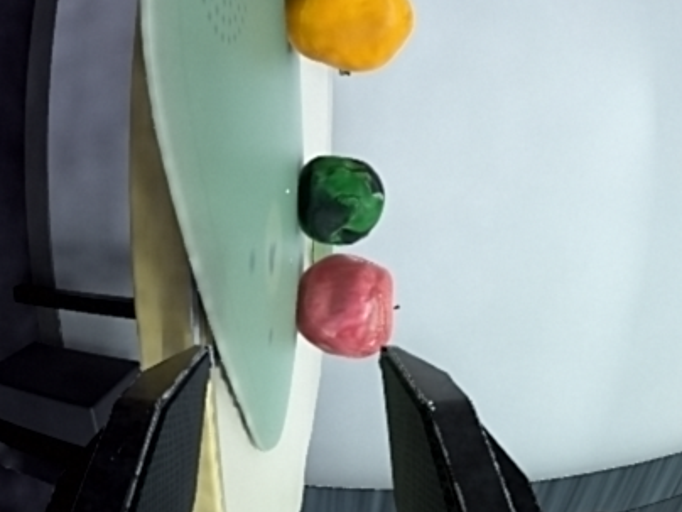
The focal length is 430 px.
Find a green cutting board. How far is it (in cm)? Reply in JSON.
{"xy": [243, 92], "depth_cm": 11.5}
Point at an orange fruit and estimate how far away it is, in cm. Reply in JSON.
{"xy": [331, 17], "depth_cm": 16.0}
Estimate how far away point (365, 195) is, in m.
0.236
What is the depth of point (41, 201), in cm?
96.4
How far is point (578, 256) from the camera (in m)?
0.836
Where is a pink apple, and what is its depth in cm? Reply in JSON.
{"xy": [355, 291], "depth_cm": 26.3}
